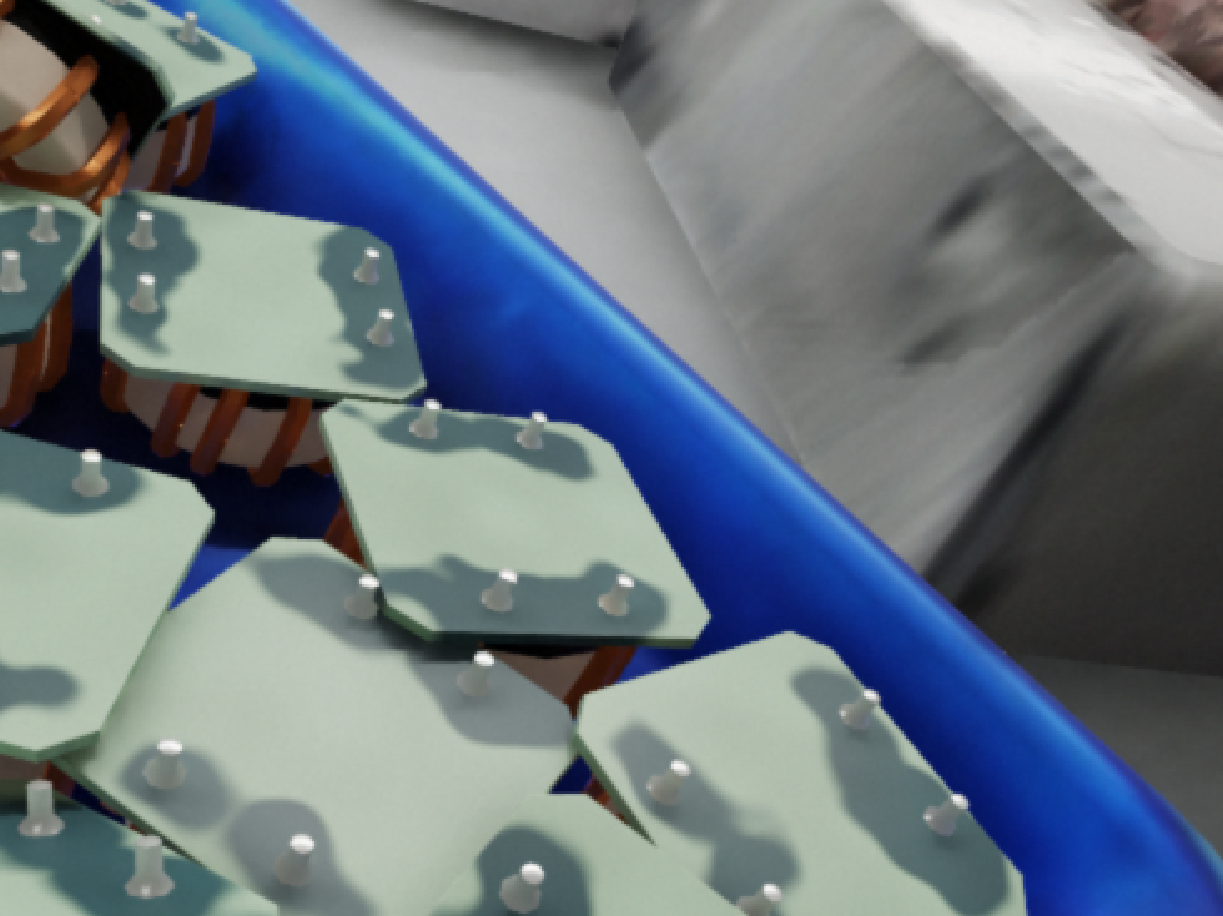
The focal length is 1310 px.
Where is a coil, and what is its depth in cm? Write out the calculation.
Location: (185, 278)
Edge pixels: (100, 321), (423, 376)
Size in the image = sqrt((423 - 100)^2 + (376 - 321)^2) = 328 px
Physical size ≈ 3.6 cm
Depth = focal length * physical size / size in the image = 1310 * 3.6 / 328 = 14.4 cm
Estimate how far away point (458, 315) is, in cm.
17.5
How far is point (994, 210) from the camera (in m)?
0.16
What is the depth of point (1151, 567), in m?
0.17
